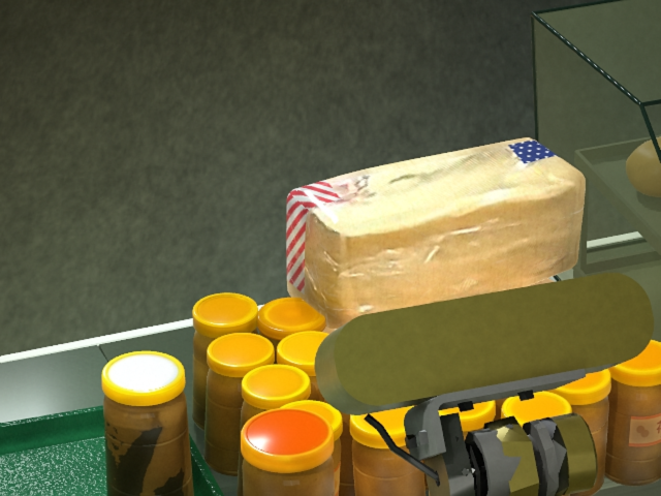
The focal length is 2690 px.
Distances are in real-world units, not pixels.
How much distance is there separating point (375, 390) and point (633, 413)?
1088 mm

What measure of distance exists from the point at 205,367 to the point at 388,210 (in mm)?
215

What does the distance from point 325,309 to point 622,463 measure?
0.954 feet

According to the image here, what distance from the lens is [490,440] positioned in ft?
4.070

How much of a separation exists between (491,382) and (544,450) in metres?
0.040

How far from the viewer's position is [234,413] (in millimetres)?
2314

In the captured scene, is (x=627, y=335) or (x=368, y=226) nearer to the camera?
(x=627, y=335)

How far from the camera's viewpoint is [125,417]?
2.228 meters

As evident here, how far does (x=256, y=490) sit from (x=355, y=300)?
268mm

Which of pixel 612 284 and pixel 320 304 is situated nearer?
pixel 612 284

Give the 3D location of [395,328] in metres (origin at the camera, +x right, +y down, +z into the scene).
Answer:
(0.030, 0.037, 1.233)

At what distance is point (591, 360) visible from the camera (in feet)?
4.106

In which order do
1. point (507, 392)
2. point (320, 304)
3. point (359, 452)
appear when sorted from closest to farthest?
point (507, 392) → point (359, 452) → point (320, 304)

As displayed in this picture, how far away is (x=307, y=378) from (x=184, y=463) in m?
0.126

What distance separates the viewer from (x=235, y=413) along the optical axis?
2.314 meters

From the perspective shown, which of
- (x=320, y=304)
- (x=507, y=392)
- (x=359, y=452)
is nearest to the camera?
(x=507, y=392)

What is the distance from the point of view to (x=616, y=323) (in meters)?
1.257

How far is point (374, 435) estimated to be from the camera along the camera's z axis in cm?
219.7

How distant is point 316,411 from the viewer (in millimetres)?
2229

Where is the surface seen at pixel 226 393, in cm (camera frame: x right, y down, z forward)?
(-8.9, 12.4, 230.8)

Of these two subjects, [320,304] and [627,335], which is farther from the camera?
[320,304]

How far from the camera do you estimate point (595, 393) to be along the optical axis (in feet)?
7.378

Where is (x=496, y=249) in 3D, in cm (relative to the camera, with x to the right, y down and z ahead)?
(14.7, 0.1, 238.9)
